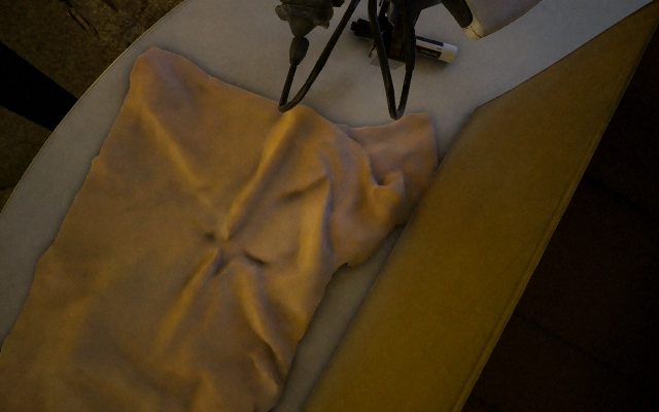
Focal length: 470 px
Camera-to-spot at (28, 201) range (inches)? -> 18.1
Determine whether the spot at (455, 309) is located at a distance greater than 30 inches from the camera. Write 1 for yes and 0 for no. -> 0
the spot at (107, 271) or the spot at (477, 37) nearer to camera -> spot at (477, 37)
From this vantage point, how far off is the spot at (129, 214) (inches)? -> 18.6
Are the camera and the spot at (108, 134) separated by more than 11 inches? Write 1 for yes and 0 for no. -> 1
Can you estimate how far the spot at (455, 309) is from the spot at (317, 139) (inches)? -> 9.7
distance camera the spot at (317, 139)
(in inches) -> 19.1
